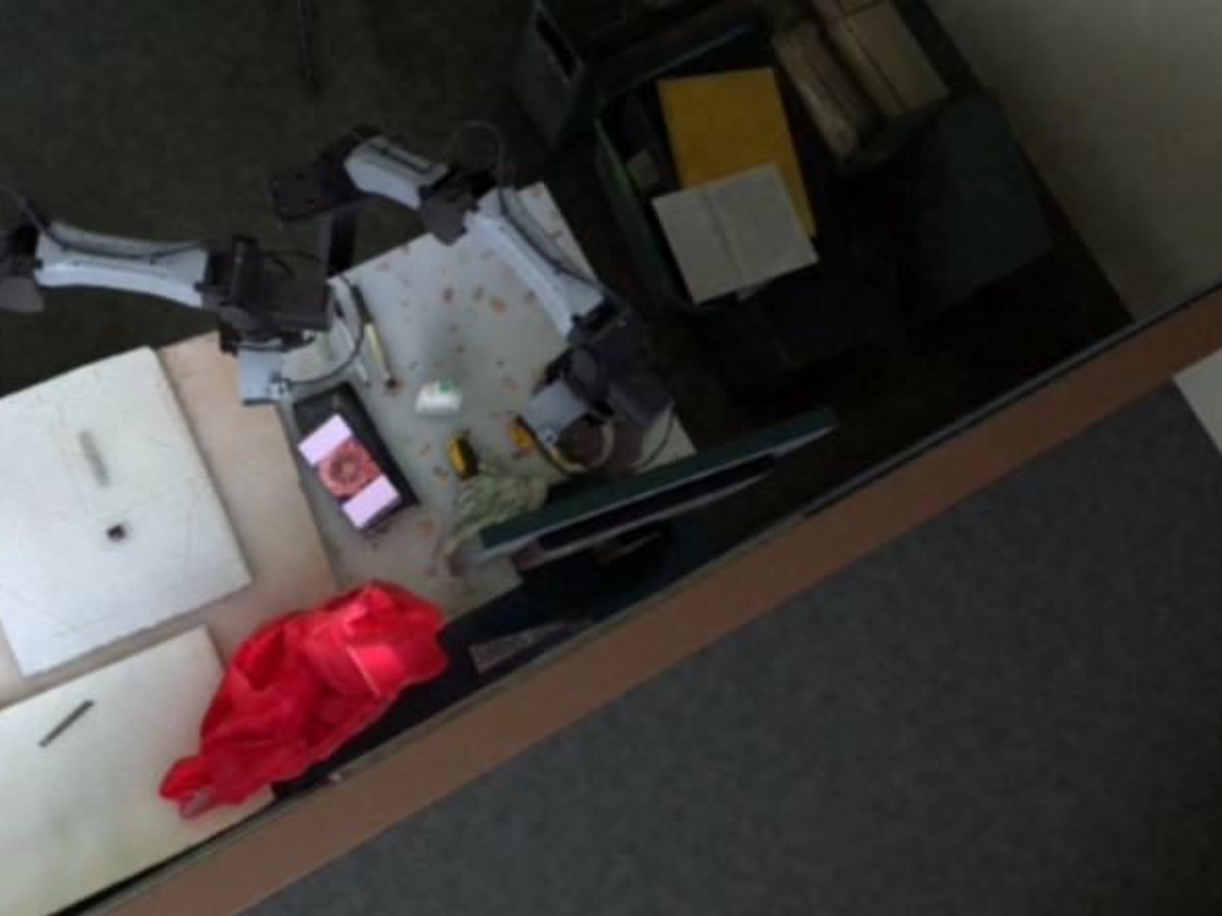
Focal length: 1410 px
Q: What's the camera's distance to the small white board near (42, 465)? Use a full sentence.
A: The distance between the lens and the small white board near (42, 465) is 1.79 meters.
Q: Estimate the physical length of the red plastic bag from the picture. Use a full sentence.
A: The object referred to as the red plastic bag is roughly 0.38 meters long.
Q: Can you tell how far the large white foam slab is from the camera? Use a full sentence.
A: From where the picture was taken, the large white foam slab is about 1.66 meters away.
